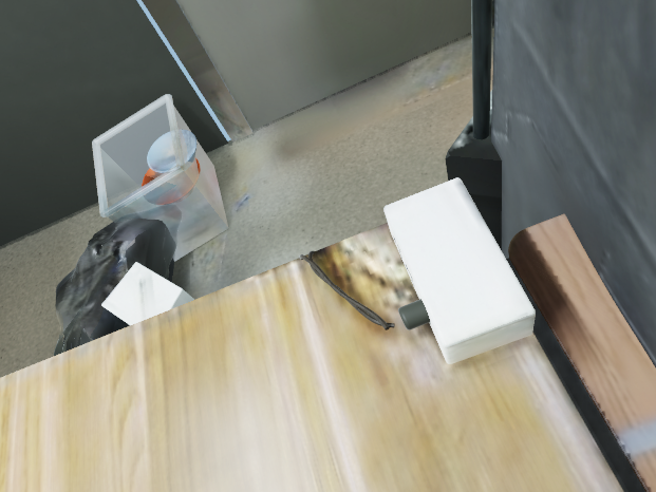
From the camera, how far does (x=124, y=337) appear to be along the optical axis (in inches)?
21.08

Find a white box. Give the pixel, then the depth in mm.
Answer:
(429, 250), 436 mm

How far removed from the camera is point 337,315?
0.482 metres

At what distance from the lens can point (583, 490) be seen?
1.197ft

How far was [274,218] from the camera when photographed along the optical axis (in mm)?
1688

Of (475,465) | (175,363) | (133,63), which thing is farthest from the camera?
(133,63)

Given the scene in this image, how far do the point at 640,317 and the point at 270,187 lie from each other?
141.6cm

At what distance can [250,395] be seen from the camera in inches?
18.37

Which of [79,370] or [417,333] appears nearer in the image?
[417,333]

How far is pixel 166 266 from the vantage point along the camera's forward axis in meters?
1.573

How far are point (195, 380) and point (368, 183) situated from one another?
4.040ft

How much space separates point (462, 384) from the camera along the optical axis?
1.384 feet

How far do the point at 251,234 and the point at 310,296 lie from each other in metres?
1.202

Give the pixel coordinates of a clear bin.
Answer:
(179, 174)

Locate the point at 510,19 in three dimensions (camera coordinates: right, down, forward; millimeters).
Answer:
(174, -216, 514)

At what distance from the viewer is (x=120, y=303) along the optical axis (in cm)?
108.9

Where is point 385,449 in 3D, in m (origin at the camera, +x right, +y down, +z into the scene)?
(0.044, 0.157, 0.414)

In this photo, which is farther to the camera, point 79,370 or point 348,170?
point 348,170

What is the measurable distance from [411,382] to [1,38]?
1.470 metres
